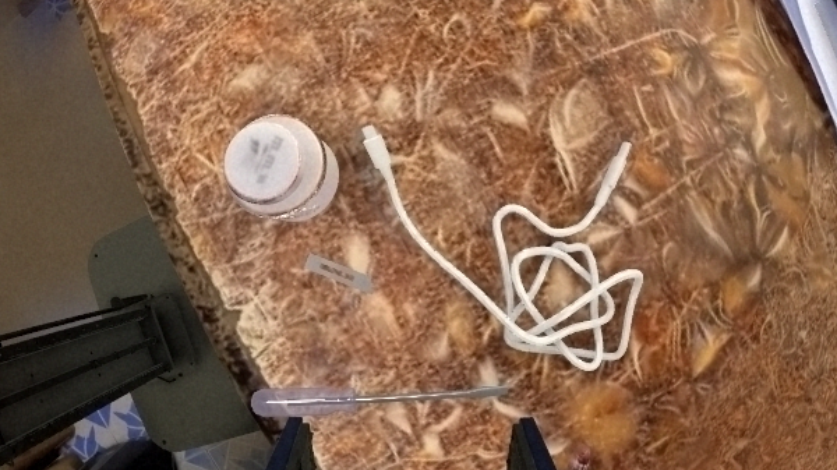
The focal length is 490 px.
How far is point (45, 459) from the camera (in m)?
1.29
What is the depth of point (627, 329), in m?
0.25
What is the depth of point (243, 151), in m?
0.22
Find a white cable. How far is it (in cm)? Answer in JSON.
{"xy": [378, 158], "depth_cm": 25.1}
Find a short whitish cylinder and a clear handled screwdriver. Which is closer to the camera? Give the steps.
Short whitish cylinder: at (269, 165), depth: about 21.6 cm
Clear handled screwdriver: at (297, 405), depth: about 26.6 cm
Comparison: 21.6 < 26.6
Answer: short whitish cylinder
